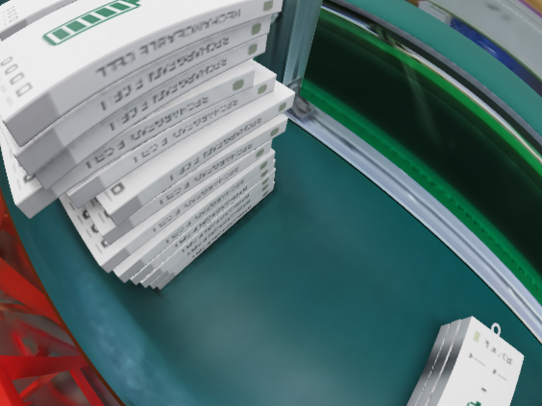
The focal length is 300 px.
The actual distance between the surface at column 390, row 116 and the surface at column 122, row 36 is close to 37.3 cm.
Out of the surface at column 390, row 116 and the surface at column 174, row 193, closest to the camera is the surface at column 174, row 193.
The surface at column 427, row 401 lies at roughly 16.3 cm from the camera.
